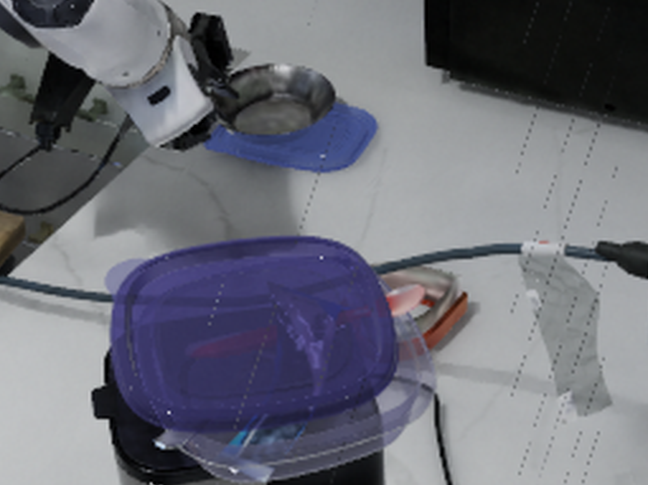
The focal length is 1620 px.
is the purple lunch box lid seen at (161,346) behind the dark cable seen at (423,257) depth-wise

nope

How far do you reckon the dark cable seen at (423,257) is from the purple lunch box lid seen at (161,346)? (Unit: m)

approximately 0.33m

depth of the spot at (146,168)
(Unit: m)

approximately 1.66m

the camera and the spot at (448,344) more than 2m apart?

nope

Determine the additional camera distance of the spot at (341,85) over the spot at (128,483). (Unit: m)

approximately 0.77m

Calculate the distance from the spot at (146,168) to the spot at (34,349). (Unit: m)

approximately 0.28m

